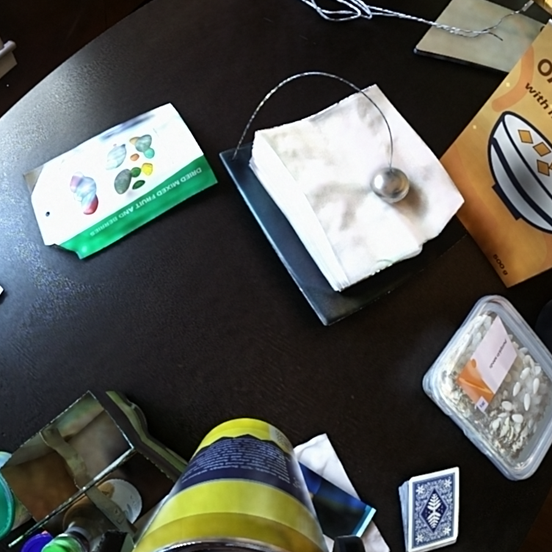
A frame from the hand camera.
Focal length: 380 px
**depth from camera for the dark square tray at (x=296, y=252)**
38.9cm

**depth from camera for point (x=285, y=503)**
9.3cm

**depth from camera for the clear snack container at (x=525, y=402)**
33.9cm

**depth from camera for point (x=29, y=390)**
33.8cm

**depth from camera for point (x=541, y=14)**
76.8cm

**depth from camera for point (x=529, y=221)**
36.7cm

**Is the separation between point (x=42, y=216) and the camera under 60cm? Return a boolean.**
True

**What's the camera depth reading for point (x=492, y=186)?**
39.1cm

